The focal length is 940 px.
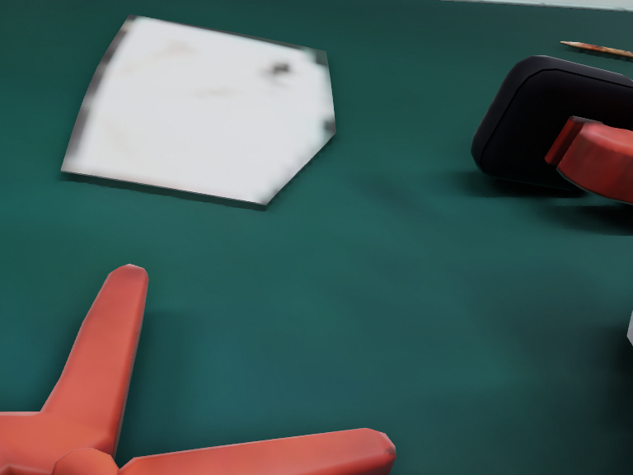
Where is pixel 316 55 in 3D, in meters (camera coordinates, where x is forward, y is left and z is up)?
(0.282, 0.000, 0.055)

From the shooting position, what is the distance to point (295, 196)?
22.9cm

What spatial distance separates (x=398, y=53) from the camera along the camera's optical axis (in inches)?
11.82

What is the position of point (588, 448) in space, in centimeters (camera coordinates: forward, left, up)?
(18.5, -5.4, -4.2)

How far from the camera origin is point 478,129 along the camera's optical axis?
0.788 ft

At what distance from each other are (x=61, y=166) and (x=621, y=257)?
14.0cm

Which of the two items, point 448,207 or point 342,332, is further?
point 448,207

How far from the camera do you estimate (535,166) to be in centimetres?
24.3

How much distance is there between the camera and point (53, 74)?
0.813 feet

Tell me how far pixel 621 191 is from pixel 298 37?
11.2 centimetres

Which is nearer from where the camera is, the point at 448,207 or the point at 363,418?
the point at 363,418

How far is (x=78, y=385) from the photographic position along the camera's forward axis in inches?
5.92

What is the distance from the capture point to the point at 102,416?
5.76 inches

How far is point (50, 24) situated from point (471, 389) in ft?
0.525

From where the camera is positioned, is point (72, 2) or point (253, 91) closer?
point (253, 91)

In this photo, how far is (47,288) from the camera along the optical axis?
188 millimetres

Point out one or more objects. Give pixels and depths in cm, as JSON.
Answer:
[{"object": "white paper slip", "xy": [242, 97], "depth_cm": 25.4}]

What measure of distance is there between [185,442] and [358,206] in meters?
0.085
